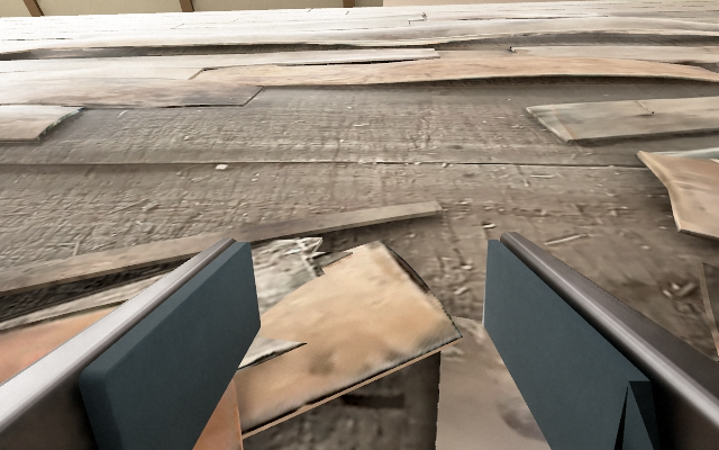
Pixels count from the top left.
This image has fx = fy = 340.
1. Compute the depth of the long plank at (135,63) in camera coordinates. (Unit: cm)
56.6 centimetres
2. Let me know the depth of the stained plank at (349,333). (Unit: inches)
5.6 inches
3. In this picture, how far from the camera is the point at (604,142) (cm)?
31.5 centimetres
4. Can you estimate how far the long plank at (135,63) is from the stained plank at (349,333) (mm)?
639 millimetres
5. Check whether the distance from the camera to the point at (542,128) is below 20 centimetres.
no
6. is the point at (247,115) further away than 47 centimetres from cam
no
